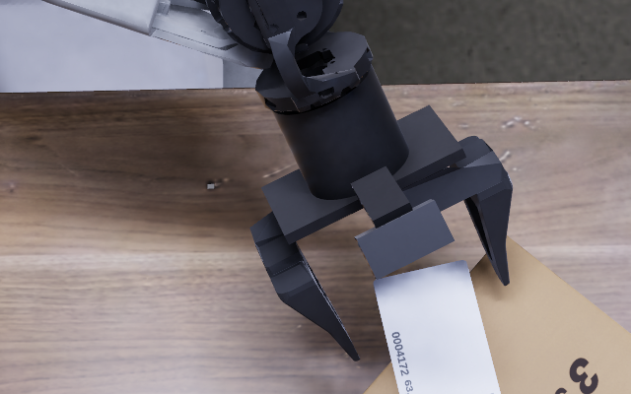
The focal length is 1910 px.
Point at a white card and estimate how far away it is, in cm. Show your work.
Pixel: (438, 311)
Edge pixels: (388, 348), (483, 325)
Apparent span = √((483 - 388)² + (348 - 325)²) = 98 px
Actual span ≈ 5.4 cm
Depth = focal length × actual span / apparent span = 1910 × 5.4 / 98 = 105.2 cm
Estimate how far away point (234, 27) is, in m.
0.930
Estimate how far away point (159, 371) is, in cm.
115.2
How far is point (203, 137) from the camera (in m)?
1.201
